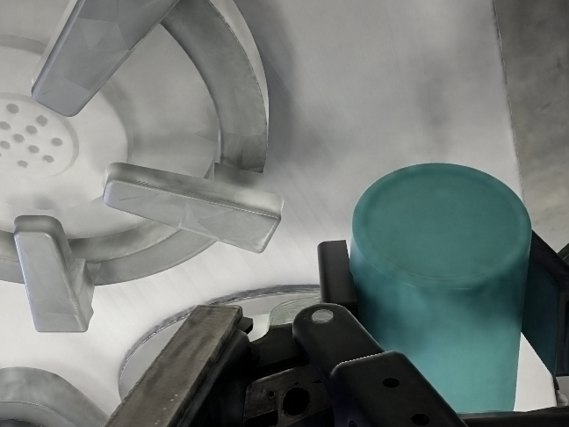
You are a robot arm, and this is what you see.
The image puts the spot at pixel 354,123 at a depth of 18.4 centimeters.
The 3D distance between the spot at pixel 141,188 and the spot at pixel 354,123 comes to 6.3 centimeters.
The spot at pixel 255,84 has a depth from the camera of 15.9 centimeters.
Relative to the camera, the spot at pixel 481,83 sits at a depth of 17.6 centimeters.
The camera sees the spot at pixel 121,192 at a depth of 16.6 centimeters.
Seen from the camera, the spot at pixel 2,267 lies at a depth of 20.6 centimeters.
